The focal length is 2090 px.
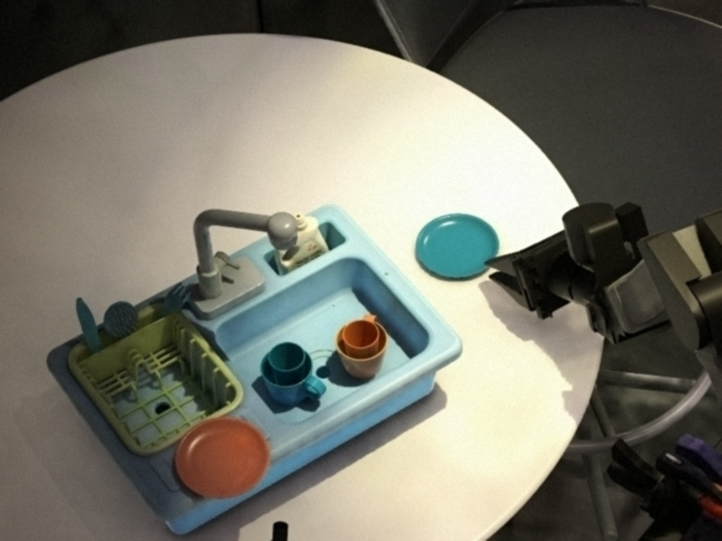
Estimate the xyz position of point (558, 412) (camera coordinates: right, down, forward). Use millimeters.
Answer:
(223, 160, 2354)

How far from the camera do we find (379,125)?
2.653 meters

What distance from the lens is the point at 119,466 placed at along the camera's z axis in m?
2.225

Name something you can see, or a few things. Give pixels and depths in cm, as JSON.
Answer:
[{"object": "orange saucer", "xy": [218, 452], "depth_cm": 221.6}, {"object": "blue toy fork", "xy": [173, 300], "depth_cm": 234.0}, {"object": "round blue toy utensil", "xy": [118, 315], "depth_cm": 231.3}, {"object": "blue saucer", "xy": [446, 238], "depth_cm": 252.4}, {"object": "yellow green dish rack", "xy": [139, 340], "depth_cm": 233.6}]

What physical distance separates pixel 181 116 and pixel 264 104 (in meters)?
0.107

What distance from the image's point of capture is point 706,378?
3.304 metres

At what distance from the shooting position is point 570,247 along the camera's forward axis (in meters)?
2.283

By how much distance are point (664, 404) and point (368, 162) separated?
1229 mm

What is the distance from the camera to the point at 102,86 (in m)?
2.723

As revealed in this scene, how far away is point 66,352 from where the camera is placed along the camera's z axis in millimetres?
2320

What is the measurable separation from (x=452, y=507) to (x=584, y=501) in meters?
1.300

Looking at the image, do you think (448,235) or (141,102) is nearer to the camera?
(448,235)

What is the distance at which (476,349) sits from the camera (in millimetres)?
2417

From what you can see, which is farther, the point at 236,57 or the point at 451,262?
the point at 236,57

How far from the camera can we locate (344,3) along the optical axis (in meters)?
3.735

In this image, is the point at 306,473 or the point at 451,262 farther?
the point at 451,262

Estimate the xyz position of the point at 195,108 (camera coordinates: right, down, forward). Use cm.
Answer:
(-21.4, -20.9, 268.9)

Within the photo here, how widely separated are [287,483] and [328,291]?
0.781 ft
